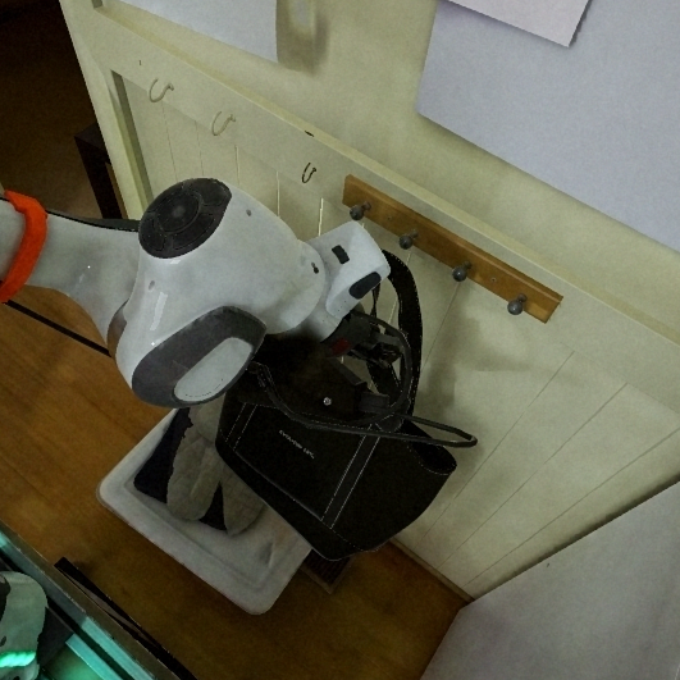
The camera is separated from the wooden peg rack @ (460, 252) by 66.8 centimetres.
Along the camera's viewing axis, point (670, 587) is 50.2 centimetres out.
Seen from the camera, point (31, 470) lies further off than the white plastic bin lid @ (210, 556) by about 22.4 centimetres.
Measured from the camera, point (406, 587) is 151.3 centimetres away.
